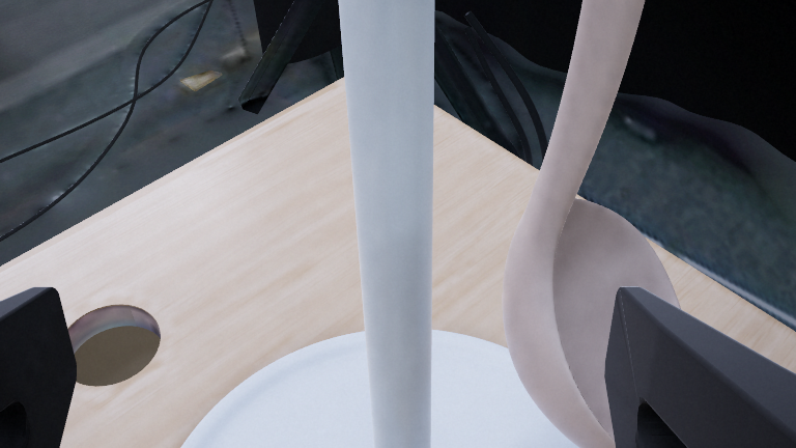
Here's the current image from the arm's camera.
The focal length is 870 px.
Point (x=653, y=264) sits 11.1 inches from the camera.
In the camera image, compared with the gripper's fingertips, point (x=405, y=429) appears lower.
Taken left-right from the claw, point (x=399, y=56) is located 0.3 inches to the right.
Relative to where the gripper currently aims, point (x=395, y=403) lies 0.3 inches to the right and 4.5 inches down.
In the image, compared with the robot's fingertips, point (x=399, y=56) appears higher.
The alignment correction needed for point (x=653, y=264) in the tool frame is 3.6 inches to the right and 3.6 inches down.
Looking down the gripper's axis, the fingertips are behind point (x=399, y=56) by 3.1 inches.
